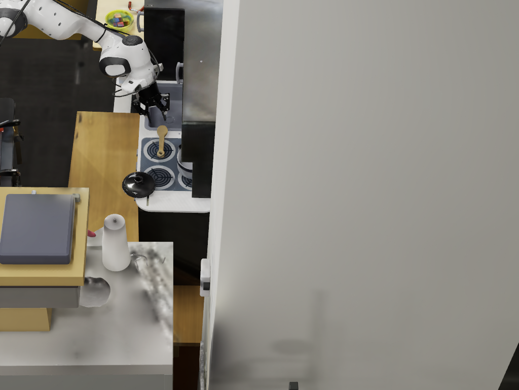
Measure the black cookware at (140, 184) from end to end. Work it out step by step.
Real size: about 11.8 cm
Edge pixels: (122, 184), (155, 184)
Size in the image = 155 - 122 = 33 px
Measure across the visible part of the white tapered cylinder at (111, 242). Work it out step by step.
Real size: about 7.5 cm
Edge pixels: (102, 242), (127, 242)
Size in the image = 127 - 102 = 25 px
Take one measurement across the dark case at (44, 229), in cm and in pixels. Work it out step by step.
Real size: about 19.9 cm
Edge pixels: (1, 229), (72, 229)
Size in the image = 72 - 1 = 71 px
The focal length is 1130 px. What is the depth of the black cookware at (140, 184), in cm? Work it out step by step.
Depth = focal length * real size / size in the image = 1130 * 11.8 / 33 = 404.1 cm
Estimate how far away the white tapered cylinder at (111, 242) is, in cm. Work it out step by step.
Depth = focal length * real size / size in the image = 1130 * 7.5 / 25 = 339.0 cm
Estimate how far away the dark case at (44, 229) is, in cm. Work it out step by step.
Depth = focal length * real size / size in the image = 1130 * 19.9 / 71 = 316.7 cm
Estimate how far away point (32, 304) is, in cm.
323.4
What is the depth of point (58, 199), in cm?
325.8
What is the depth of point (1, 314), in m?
3.266
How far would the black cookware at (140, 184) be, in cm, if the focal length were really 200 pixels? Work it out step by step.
Depth = focal length * real size / size in the image = 200 * 11.8 / 33 = 71.5 cm
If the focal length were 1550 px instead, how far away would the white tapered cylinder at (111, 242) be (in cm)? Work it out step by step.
Depth = focal length * real size / size in the image = 1550 * 7.5 / 25 = 465.0 cm
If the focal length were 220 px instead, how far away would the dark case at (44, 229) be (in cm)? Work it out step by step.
Depth = focal length * real size / size in the image = 220 * 19.9 / 71 = 61.7 cm
